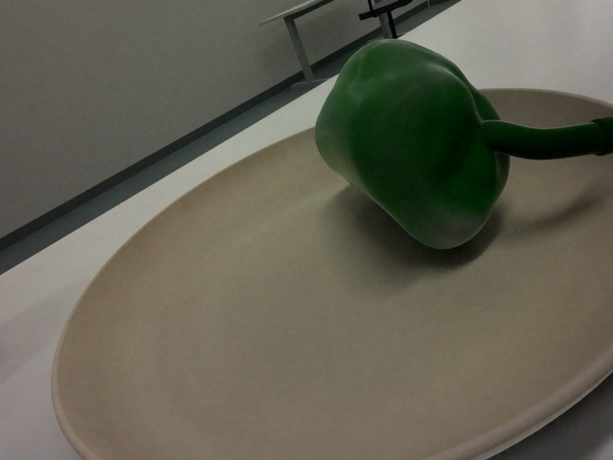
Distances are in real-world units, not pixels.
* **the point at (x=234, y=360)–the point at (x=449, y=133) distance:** 10.6 cm
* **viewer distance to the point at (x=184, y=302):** 19.6 cm
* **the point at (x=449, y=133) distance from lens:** 13.0 cm
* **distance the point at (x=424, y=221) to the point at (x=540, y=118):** 9.1 cm
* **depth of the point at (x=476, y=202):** 13.9 cm
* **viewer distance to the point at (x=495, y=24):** 45.0 cm
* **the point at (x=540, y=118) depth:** 18.4 cm
